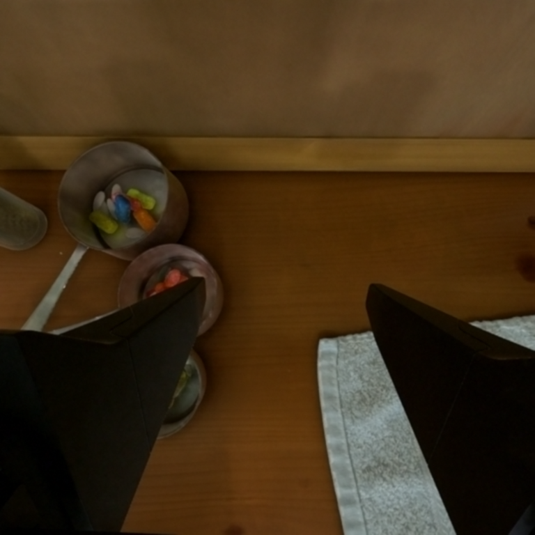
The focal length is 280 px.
> State the lateral offset of the yellow jelly sweet at x=103, y=223 with respect to the gripper tips. Tell me briefly.
Should be 14.7 cm left.
> How far is the orange jelly sweet at x=147, y=222 from my fingertips? Answer in a sentence.
The gap is 17.0 cm.
> In gripper terms, how much left/right and up/down until the tool tip points at point x=358, y=490? Reply in plain English.
Needs 5.5 cm right and 16.6 cm down to point at point x=358, y=490.
> Is point x=126, y=33 less than 7 cm from the gripper's fingertips? Write 1 for yes and 0 for no.
0
> To have my jaws aim straight at point x=269, y=309, which way in my camera view: up or down? Answer in a sentence.
Nudge it down.
> Estimate how much forward motion is left before the fingertips draw even with the yellow jelly sweet at x=103, y=223. Tell me briefly.
About 13.0 cm.
